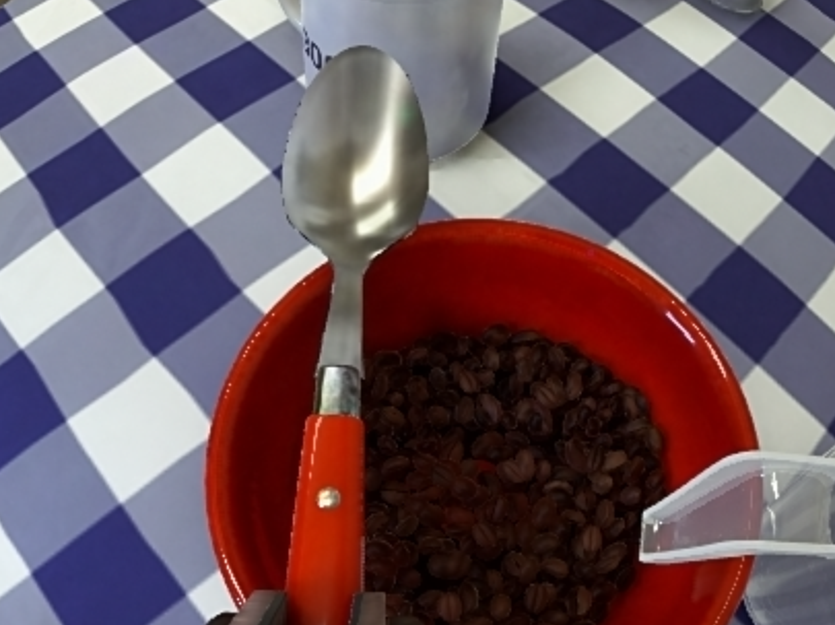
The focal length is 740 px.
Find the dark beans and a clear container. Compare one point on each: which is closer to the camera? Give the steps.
Dark beans: at (497, 450), depth ~ 24.5 cm
Clear container: at (805, 607), depth ~ 18.5 cm
Depths: 18.5 < 24.5
Closer to the camera: clear container
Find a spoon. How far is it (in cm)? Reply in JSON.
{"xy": [345, 199], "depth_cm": 20.6}
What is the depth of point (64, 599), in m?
0.224
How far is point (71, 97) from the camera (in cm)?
34.3
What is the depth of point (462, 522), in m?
0.237
